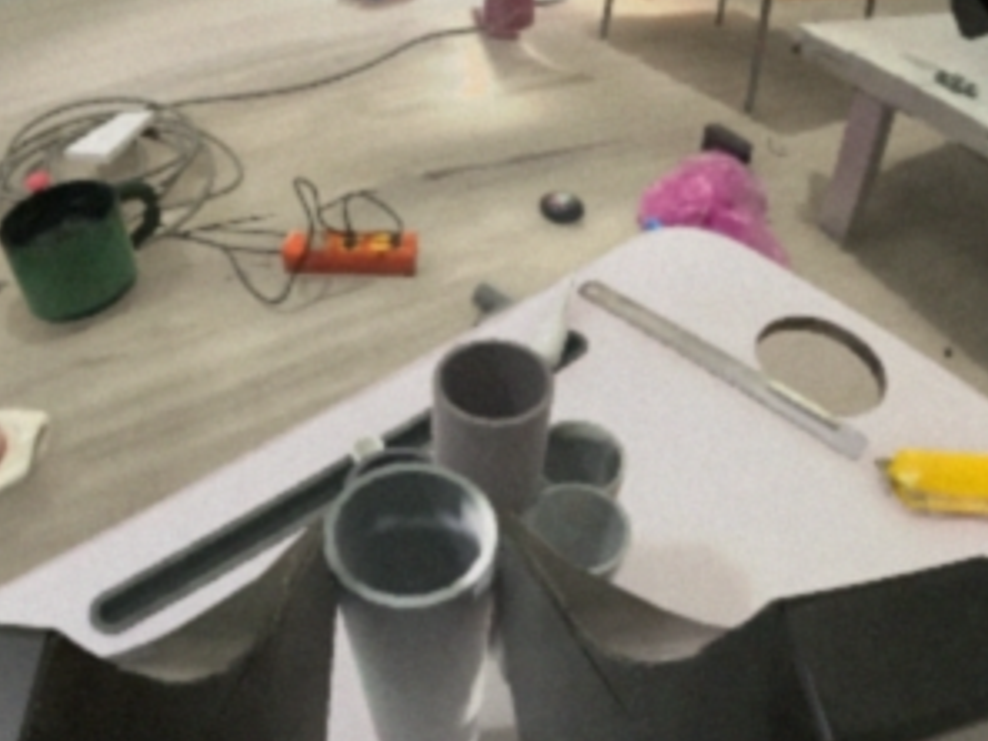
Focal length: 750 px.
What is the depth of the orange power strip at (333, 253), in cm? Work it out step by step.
Real span ≈ 16.0 cm
Edges: (281, 253), (416, 253)
Apparent span = 416 - 281 = 135 px
Depth = focal length · real span / apparent span = 750 · 16.0 / 135 = 88.9 cm
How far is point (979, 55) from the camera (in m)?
0.833
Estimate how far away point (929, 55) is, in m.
0.795
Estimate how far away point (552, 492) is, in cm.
21.8
